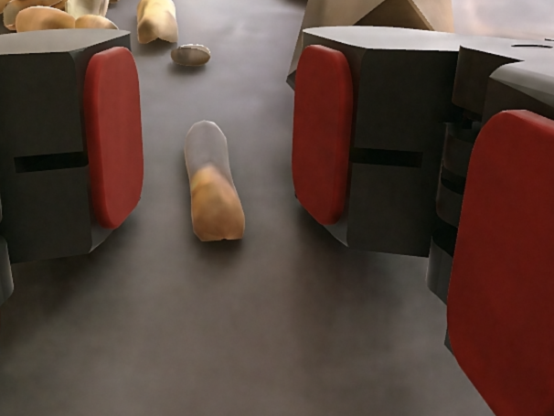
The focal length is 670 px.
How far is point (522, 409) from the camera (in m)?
0.074
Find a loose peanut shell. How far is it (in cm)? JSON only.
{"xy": [208, 171], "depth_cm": 16.9}
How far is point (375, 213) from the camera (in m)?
0.129
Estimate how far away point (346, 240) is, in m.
0.134
